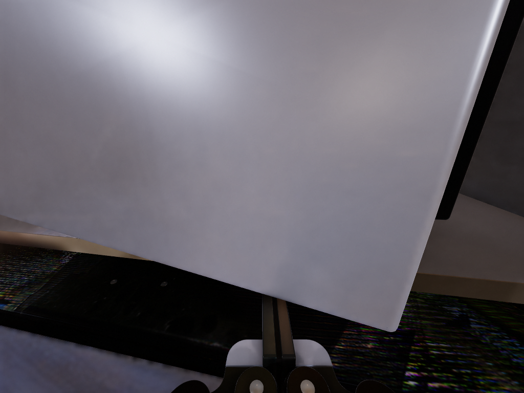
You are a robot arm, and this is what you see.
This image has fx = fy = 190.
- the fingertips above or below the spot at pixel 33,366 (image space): above
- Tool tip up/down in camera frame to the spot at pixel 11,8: up
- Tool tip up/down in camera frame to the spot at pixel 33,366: down
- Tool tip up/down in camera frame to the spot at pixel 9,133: up
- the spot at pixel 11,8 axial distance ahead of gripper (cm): 1.4
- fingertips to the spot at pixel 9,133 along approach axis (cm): 3.7
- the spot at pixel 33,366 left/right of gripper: left
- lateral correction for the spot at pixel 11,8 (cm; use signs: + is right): -12.0
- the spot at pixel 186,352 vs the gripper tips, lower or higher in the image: lower
